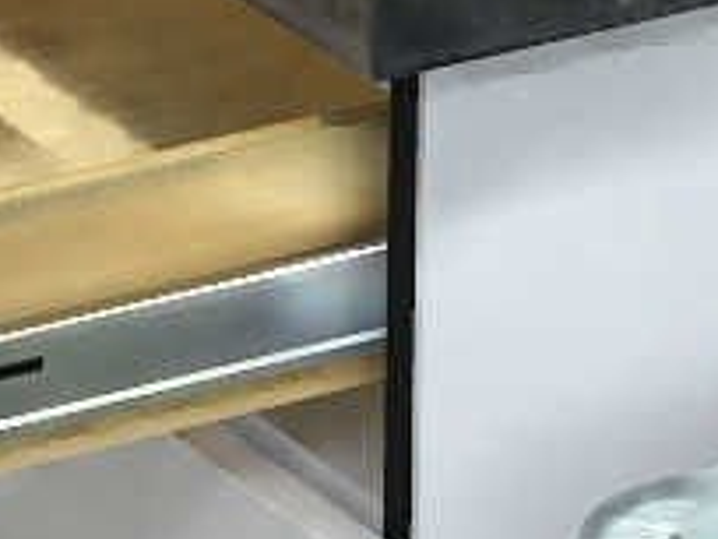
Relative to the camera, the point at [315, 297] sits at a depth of 9 feet.
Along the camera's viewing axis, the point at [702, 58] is 10 feet out.
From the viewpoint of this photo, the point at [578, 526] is 9 feet away.
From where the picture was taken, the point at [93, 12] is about 10 feet away.
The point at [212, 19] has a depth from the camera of 10 feet.
